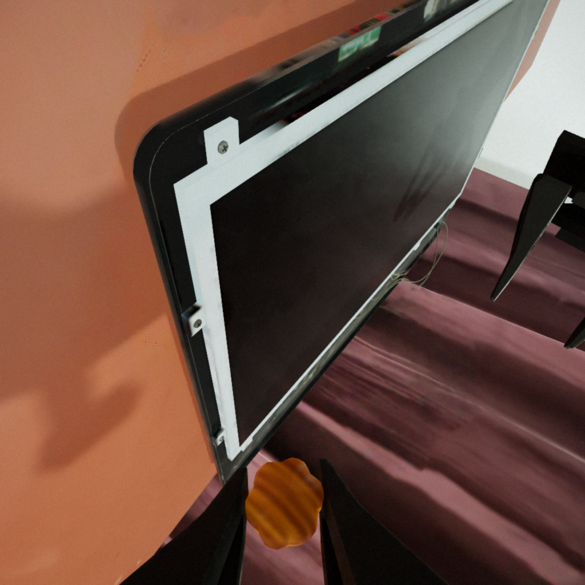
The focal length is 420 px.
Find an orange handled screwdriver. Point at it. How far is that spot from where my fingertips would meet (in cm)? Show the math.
Where the fingertips would meet: at (283, 477), depth ≈ 14.4 cm
Orange handled screwdriver: at (285, 503), depth ≈ 11.3 cm
Forward = object depth - fingertip depth = 11.3 - 14.4 = -3.1 cm
Right of the fingertips ≈ 0.1 cm
Down from the fingertips ≈ -0.7 cm
Straight-line distance = sqrt(forward^2 + right^2 + down^2) = sqrt((-3.1)^2 + 0.1^2 + (-0.7)^2) = 3.2 cm
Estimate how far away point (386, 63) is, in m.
0.199
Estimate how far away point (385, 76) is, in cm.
20.4
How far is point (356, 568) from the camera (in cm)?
8.1
